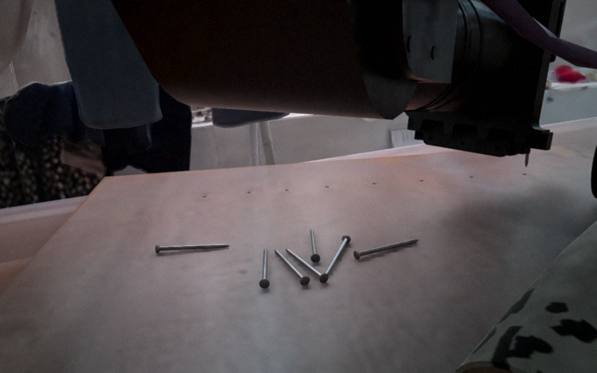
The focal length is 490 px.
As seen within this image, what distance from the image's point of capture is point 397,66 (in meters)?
0.119

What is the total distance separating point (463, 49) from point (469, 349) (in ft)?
0.381

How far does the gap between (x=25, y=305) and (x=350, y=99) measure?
0.588 ft

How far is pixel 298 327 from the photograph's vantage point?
19.0 cm

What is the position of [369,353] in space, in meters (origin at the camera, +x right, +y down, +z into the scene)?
(0.025, 0.059, 0.174)

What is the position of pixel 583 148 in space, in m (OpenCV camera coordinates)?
(0.234, -0.031, 0.401)

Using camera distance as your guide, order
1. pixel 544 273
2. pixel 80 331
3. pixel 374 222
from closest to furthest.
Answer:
1. pixel 544 273
2. pixel 80 331
3. pixel 374 222

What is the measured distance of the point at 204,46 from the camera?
0.124 m

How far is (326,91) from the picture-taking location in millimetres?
119

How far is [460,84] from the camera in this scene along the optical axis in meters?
0.211

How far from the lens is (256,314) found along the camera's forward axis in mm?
200

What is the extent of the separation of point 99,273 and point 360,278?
12.6 centimetres

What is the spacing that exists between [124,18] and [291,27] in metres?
0.050

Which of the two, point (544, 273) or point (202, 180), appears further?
point (202, 180)

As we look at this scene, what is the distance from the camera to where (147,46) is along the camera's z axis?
0.133 meters

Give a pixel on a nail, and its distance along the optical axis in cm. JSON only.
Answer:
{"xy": [322, 280], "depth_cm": 21.9}

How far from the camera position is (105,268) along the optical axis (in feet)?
0.796

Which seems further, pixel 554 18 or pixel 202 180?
pixel 202 180
